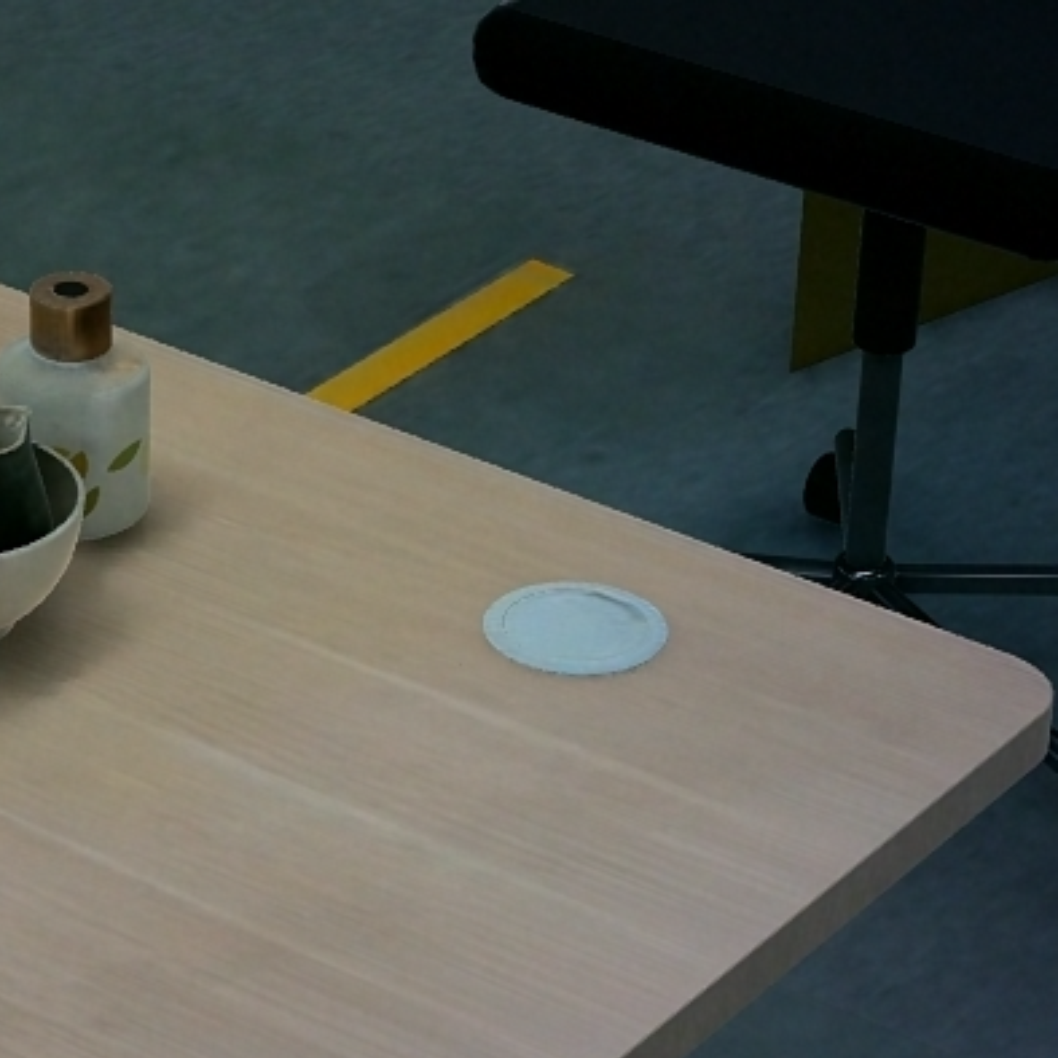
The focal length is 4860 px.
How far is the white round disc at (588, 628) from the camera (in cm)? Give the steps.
Physical span ≈ 7.7 cm
Endpoints: (483, 628), (668, 628)
Span in pixels = 668 − 483 = 185 px
Distance = focal length × physical span ÷ span in pixels = 4860 × 7.7 ÷ 185 = 202.3 cm
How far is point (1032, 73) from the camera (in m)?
3.058
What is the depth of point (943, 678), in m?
1.990
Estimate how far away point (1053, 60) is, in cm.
307.7
